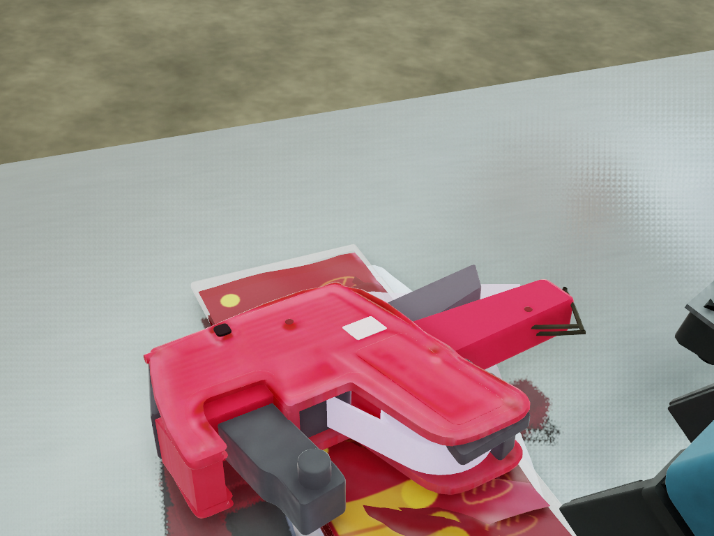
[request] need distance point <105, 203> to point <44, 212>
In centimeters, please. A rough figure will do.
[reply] roughly 4 centimetres
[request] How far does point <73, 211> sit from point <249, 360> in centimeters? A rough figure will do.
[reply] Around 25 centimetres.
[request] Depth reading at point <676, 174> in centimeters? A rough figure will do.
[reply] Maybe 76 centimetres.
